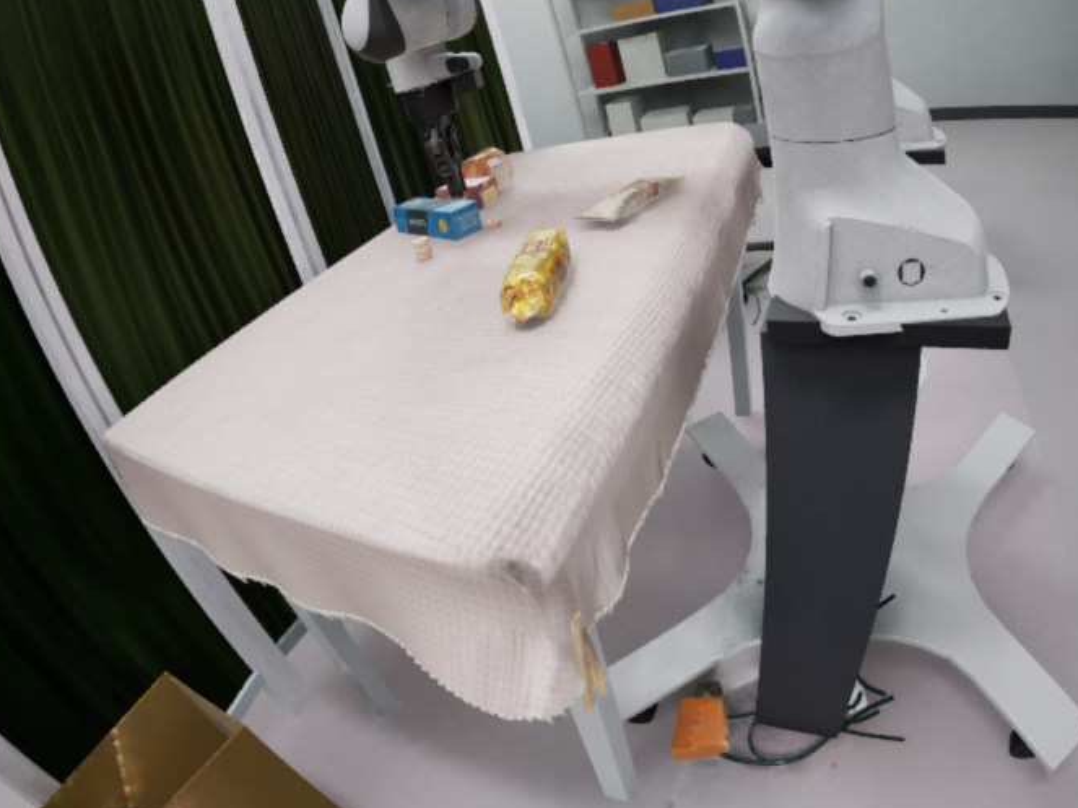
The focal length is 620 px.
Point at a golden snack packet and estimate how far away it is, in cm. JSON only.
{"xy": [545, 254], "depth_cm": 65.9}
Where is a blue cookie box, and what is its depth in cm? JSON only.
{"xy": [415, 218], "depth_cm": 103.5}
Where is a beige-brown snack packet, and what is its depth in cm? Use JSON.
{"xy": [625, 200], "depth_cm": 82.4}
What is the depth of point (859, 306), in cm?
42.7
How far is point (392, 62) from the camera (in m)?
0.809
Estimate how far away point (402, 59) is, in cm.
79.8
